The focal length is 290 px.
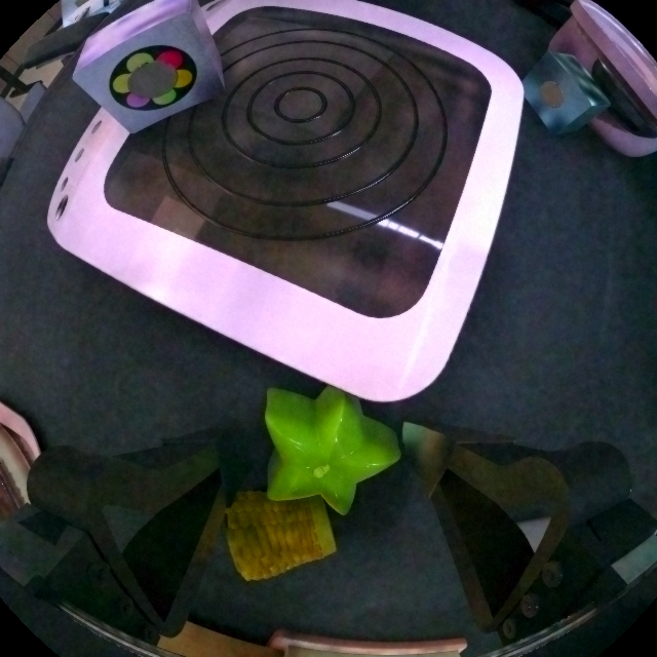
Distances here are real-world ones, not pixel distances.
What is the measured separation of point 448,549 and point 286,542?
0.308ft

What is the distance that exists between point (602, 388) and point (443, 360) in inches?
5.18

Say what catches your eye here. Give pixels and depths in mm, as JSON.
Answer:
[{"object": "green star shaped toy", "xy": [311, 450], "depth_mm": 80}, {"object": "green block", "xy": [549, 82], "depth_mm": 83}]

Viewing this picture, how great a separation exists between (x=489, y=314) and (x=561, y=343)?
48 millimetres

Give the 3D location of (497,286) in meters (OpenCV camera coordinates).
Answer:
(0.072, -0.018, 0.110)

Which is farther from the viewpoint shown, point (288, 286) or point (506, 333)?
point (506, 333)

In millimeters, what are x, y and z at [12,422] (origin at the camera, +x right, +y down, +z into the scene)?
(-196, 58, 98)

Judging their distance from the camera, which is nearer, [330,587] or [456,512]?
[456,512]

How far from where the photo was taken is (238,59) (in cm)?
7.2

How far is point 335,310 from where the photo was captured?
0.247 feet

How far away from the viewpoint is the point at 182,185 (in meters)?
0.073

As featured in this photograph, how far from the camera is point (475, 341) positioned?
11.0 centimetres

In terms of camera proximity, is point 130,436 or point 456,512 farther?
point 130,436

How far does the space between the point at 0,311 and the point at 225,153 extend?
20.0cm

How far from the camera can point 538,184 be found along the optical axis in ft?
0.355

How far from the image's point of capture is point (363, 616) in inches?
4.56

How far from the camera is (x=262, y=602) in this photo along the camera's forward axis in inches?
4.52

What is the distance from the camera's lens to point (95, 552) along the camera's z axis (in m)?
0.028
